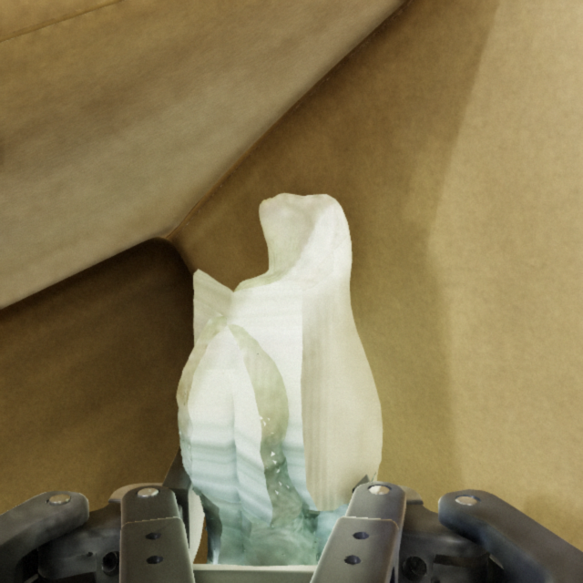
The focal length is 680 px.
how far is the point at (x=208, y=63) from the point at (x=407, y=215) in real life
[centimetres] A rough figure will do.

The actual distance between the point at (x=407, y=215) and the point at (x=208, y=63) is close to 7 cm.

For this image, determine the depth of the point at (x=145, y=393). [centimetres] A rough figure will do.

The camera sees the point at (x=145, y=393) at a depth of 34 cm.

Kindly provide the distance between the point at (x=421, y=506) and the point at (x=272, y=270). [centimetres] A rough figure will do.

Measured point to point, the point at (x=421, y=506) and the point at (x=272, y=270) are 7 cm apart.

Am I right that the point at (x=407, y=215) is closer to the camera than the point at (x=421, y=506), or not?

no

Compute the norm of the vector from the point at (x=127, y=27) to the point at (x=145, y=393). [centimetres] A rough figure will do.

From the point at (x=127, y=27) to the point at (x=145, y=393) it is 25 cm.

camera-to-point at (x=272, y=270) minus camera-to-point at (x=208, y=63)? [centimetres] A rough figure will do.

The point at (x=272, y=270) sits deeper in the scene than the point at (x=208, y=63), by 3 cm.

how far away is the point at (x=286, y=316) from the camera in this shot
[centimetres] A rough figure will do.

The point at (x=286, y=316) is at a depth of 15 cm.

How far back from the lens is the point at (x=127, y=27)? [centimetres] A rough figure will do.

In this image, the depth of the point at (x=127, y=27) is roughly 11 cm.

